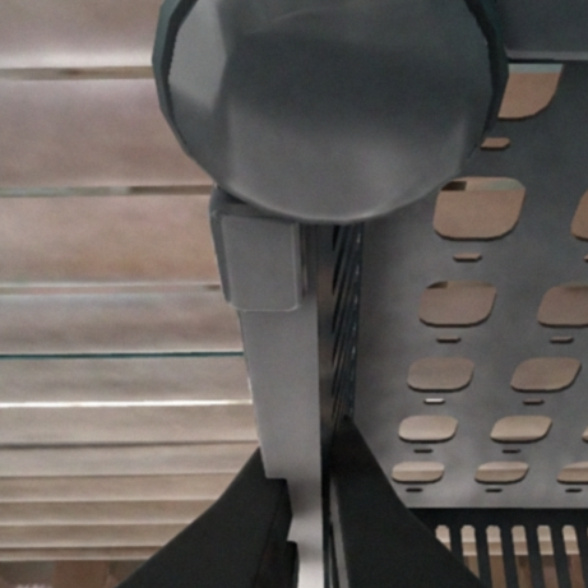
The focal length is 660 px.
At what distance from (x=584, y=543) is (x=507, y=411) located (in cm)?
5.8

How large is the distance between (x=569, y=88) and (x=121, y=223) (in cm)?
12.1

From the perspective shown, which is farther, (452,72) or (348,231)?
(348,231)

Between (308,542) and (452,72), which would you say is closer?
(452,72)

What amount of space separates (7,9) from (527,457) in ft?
0.460

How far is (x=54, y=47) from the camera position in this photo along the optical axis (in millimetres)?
135

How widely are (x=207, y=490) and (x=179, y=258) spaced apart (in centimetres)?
14.5

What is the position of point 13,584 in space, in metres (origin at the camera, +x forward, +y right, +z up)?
(0.361, -0.149, -0.156)

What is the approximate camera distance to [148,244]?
0.175 m

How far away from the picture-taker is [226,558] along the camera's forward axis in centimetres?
6.4

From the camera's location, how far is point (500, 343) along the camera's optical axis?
11.4 cm

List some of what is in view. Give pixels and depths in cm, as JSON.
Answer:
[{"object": "black plastic crate", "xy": [336, 69], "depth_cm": 3.5}]

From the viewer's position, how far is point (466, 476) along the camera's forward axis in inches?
6.06

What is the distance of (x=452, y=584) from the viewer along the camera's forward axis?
59 mm

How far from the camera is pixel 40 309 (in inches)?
7.77

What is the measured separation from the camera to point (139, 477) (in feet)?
0.928

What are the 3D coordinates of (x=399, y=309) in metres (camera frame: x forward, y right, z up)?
(0.108, 0.018, -0.003)

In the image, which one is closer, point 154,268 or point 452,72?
point 452,72
